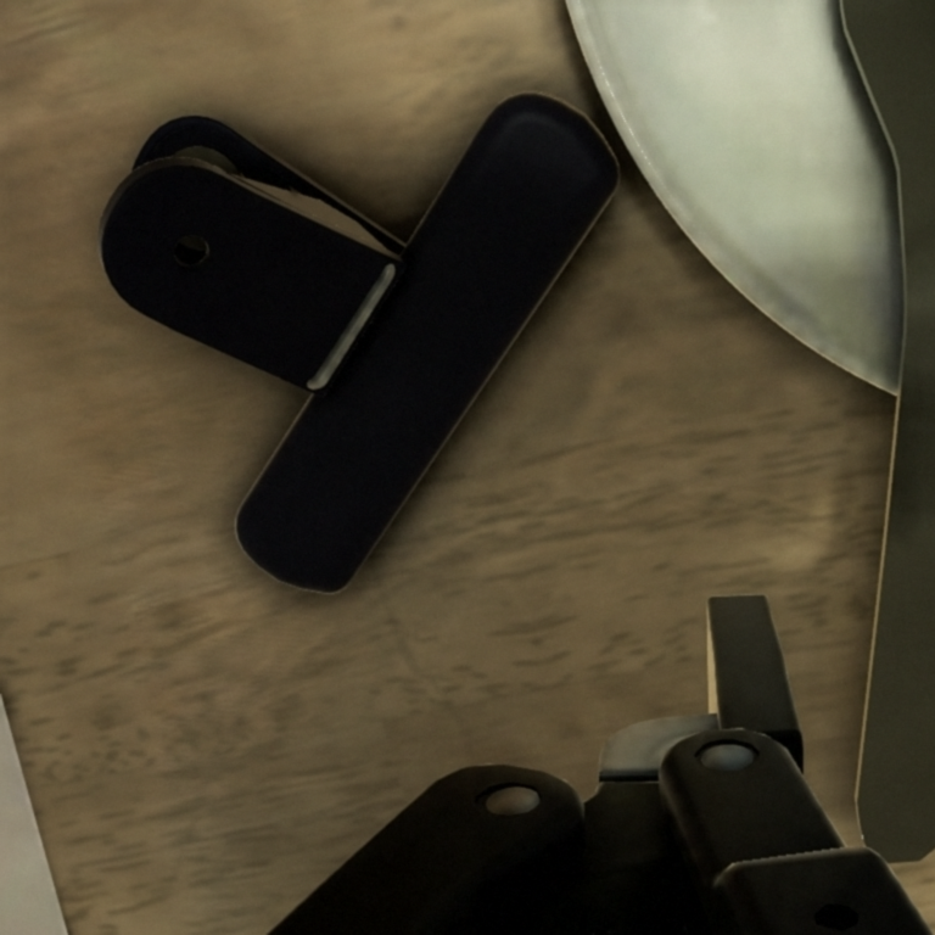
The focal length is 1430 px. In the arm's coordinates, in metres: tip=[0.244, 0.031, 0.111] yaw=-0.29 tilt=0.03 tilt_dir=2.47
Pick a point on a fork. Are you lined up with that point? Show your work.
Fork: pixel (916, 82)
Spot straight below the gripper: (834, 495)
Gap right in the picture: about 0.009 m
Gap up in the picture: about 0.065 m
Picture right, in the arm's axes = (cos(yaw), sin(yaw)) = (cos(-0.29), sin(-0.29)) = (0.958, -0.286)
Picture up, in the arm's axes = (-sin(yaw), cos(yaw)) = (0.286, 0.958)
Move = gap right * picture right + gap up * picture up = 0.009 * (0.958, -0.286) + 0.065 * (0.286, 0.958) = (0.027, 0.060) m
Target = tip + move = (0.244, 0.031) + (0.027, 0.060) = (0.271, 0.091) m
Length of the move = sqrt(0.027^2 + 0.060^2) = 0.066 m
Lined up (within 0.02 m)? 0.066 >= 0.02, so no
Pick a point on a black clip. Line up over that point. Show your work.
Black clip: pixel (490, 263)
Spot straight below the gripper: (834, 495)
Gap right in the picture: about -0.053 m
Gap up in the picture: about 0.042 m
Picture right, in the arm's axes = (cos(yaw), sin(yaw)) = (cos(-0.29), sin(-0.29)) = (0.958, -0.286)
Picture up, in the arm's axes = (-sin(yaw), cos(yaw)) = (0.286, 0.958)
Move = gap right * picture right + gap up * picture up = -0.053 * (0.958, -0.286) + 0.042 * (0.286, 0.958) = (-0.039, 0.055) m
Target = tip + move = (0.244, 0.031) + (-0.039, 0.055) = (0.205, 0.086) m
Length of the move = sqrt((-0.039)^2 + 0.055^2) = 0.067 m
Already lined up (within 0.02 m)? 0.067 >= 0.02, so no
